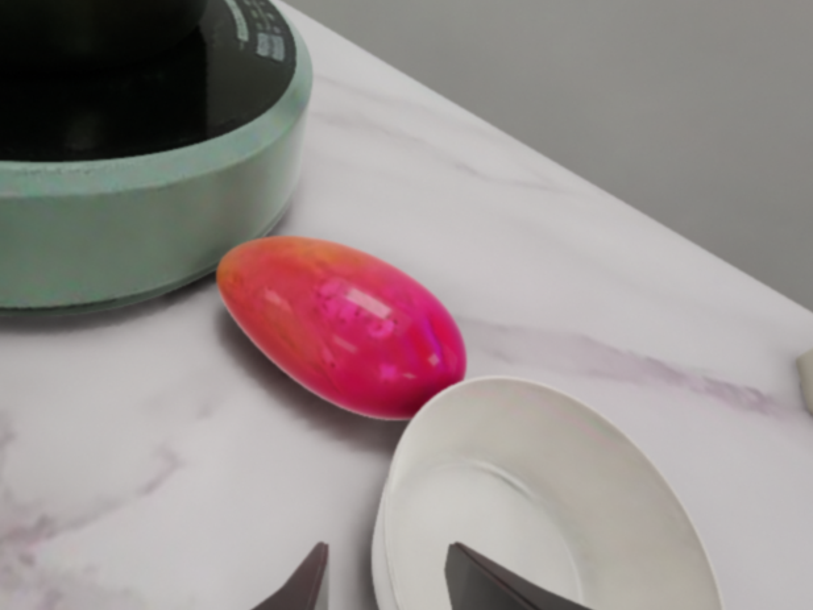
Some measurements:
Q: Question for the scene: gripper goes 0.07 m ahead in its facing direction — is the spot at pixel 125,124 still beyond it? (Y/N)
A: Y
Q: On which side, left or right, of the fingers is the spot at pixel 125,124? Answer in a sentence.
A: In this image, the spot at pixel 125,124 sits on the gripper's left.
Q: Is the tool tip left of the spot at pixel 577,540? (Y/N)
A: Y
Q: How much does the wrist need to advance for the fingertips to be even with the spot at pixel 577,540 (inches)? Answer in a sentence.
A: Along the tool axis, the spot at pixel 577,540 sits beyond the tool tip by 2.1 in.
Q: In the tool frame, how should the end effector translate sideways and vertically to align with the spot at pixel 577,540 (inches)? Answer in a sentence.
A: Aligning the claw with the spot at pixel 577,540 in the gripper frame takes 3.4 in right and 2.5 in down.
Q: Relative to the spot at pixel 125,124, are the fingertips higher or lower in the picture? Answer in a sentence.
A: The fingertips are lower in the picture.
